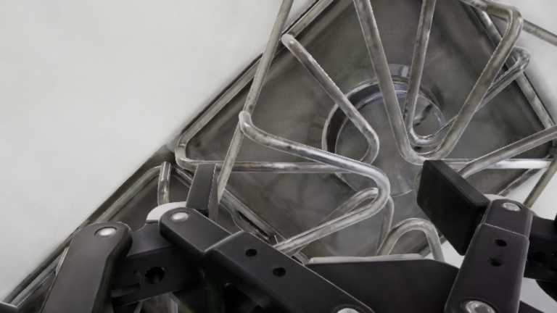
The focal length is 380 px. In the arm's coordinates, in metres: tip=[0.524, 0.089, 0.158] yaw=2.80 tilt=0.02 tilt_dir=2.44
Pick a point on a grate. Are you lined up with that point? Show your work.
Grate: at (512, 14)
Going straight down, the gripper lands at: (281, 98)
Offset right in the picture: about 0.104 m
Offset up in the picture: about 0.065 m
Picture right, in the arm's axes = (cos(yaw), sin(yaw)) = (cos(2.80), sin(2.80)) = (-0.942, 0.335)
Picture up, in the arm's axes = (-sin(yaw), cos(yaw)) = (-0.335, -0.942)
Move = offset right * picture right + offset up * picture up = 0.104 * (-0.942, 0.335) + 0.065 * (-0.335, -0.942) = (-0.120, -0.026) m
New position = tip + move = (0.524, 0.089) + (-0.120, -0.026) = (0.404, 0.063) m
Distance to move = sqrt((-0.120)^2 + (-0.026)^2) = 0.123 m
Lined up (within 0.02 m)? 0.123 >= 0.02, so no
